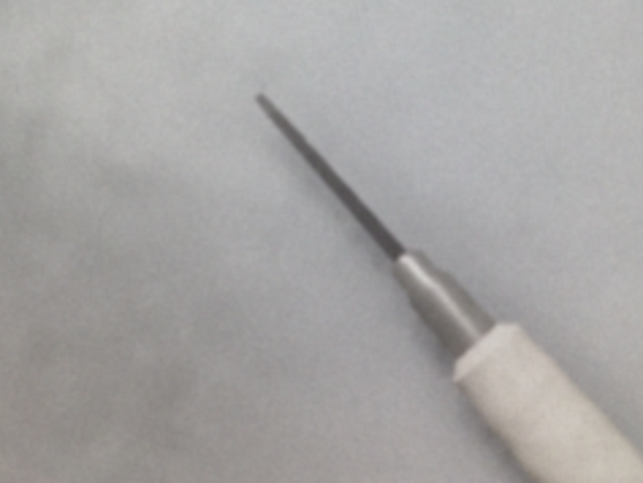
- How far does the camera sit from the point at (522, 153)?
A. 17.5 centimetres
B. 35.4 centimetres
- A.
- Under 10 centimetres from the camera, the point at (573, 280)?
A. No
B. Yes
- A.
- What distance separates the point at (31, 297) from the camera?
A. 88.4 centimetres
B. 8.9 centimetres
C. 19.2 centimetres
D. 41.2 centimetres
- C.
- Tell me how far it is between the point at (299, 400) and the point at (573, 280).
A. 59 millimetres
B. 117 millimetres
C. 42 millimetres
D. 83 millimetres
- C.
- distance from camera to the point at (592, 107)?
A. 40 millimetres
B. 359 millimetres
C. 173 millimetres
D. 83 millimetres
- C.
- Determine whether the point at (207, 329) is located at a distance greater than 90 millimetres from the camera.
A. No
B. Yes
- B.
